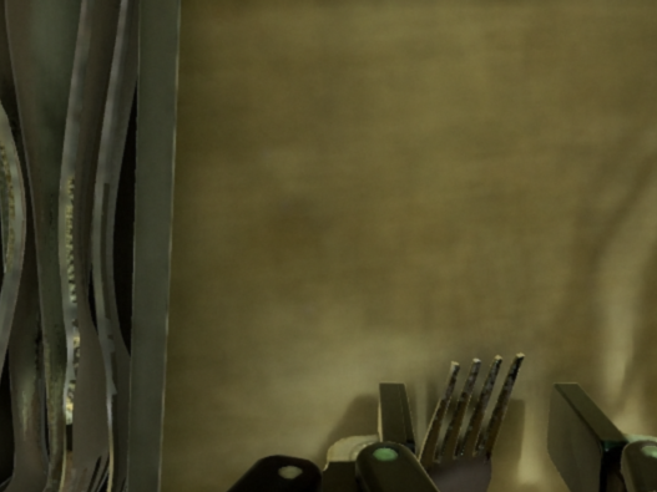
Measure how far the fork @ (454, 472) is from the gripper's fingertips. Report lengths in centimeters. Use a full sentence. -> The gap between the jaw tips and the fork @ (454, 472) is about 2.8 centimeters.
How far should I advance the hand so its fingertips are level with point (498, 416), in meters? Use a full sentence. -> Depth-wise, along the approach, point (498, 416) lies in front of the fingers by 0.005 meters.
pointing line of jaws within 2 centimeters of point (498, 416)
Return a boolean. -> True
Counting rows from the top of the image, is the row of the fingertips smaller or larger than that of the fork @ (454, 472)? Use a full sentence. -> The row number is smaller for the fingertips.
